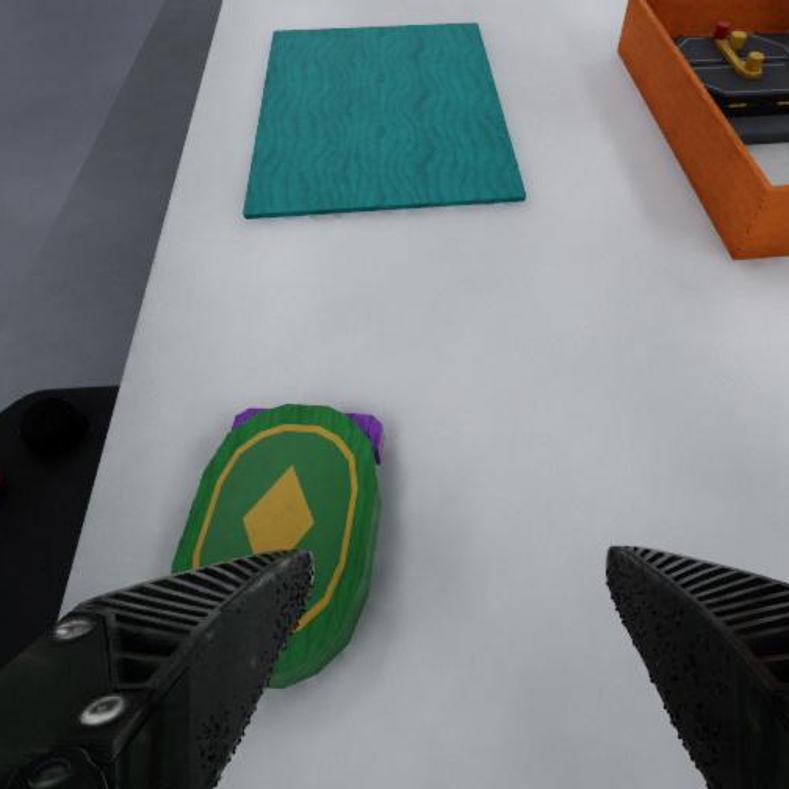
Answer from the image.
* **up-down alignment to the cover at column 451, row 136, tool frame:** 16.5 centimetres up
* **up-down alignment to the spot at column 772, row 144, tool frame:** 16.0 centimetres up
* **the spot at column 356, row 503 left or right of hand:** Left
